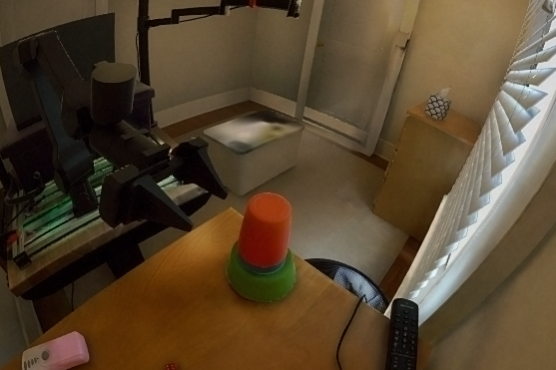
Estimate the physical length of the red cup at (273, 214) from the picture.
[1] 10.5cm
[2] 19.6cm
1
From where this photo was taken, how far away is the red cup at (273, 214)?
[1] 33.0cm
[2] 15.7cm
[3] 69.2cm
1
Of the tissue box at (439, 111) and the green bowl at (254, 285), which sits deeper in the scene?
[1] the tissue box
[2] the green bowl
1
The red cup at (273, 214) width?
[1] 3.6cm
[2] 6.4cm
2
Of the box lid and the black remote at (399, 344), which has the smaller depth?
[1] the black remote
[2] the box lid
1
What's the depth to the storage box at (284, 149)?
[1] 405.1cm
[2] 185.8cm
2
